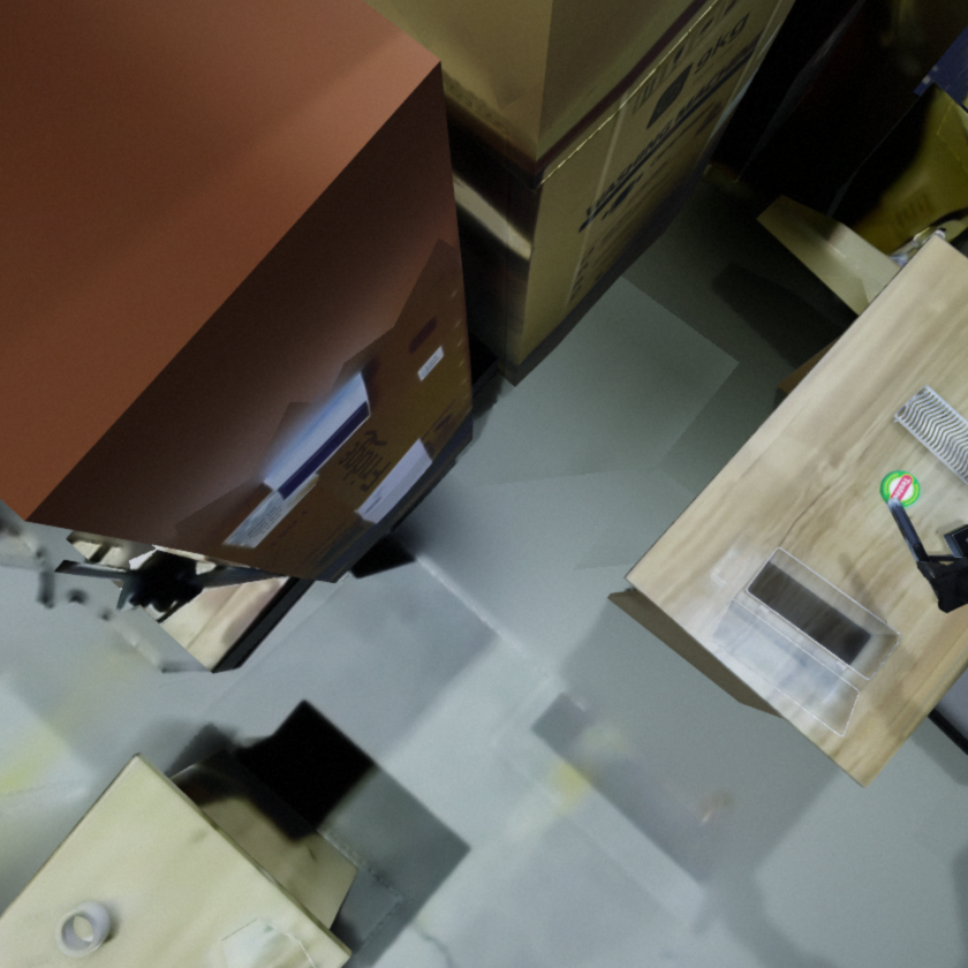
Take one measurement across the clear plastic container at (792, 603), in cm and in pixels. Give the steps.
Physical size ≈ 10.7 cm
Edge pixels: (805, 637), (839, 590)
Size in pixels = √((839 − 805)² + (637 − 590)²) = 58 px
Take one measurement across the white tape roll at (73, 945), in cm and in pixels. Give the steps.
Physical size ≈ 8.7 cm
Edge pixels: (68, 912), (97, 945)
Size in pixels = √((97 − 68)² + (945 − 912)²) = 44 px
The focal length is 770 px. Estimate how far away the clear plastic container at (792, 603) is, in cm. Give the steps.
Depth = focal length × physical size / size in pixels = 770 × 10.7 / 58 = 142.1 cm
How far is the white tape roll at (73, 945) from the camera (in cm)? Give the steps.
Depth = focal length × physical size / size in pixels = 770 × 8.7 / 44 = 152.2 cm
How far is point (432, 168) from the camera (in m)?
0.840
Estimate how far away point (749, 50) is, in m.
1.523
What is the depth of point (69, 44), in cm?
73.2
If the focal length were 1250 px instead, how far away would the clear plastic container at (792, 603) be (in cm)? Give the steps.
Depth = focal length × physical size / size in pixels = 1250 × 10.7 / 58 = 230.6 cm
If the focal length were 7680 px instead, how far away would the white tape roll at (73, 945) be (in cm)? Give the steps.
Depth = focal length × physical size / size in pixels = 7680 × 8.7 / 44 = 1518.5 cm
